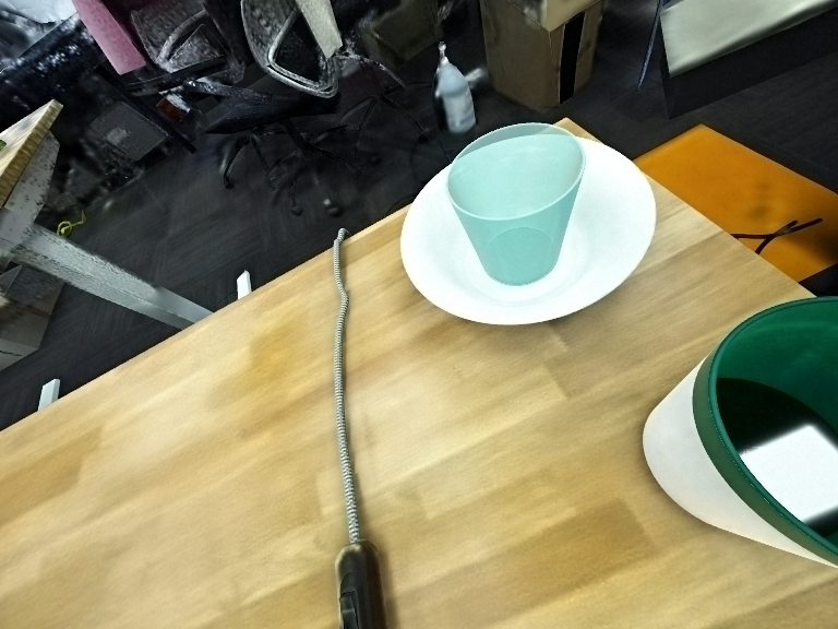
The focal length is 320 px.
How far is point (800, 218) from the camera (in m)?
0.870
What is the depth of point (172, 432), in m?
0.289
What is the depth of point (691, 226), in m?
0.223
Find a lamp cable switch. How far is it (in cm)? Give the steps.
Location: (350, 576)
Opposite edges: (337, 587), (381, 583)
Size in pixels = sqrt((381 - 337)**2 + (587 - 583)**2) = 44 px
Physical size ~ 2.4 cm
Depth = focal length * physical size / size in pixels = 320 * 2.4 / 44 = 17.5 cm
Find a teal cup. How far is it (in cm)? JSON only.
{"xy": [529, 162], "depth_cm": 21.2}
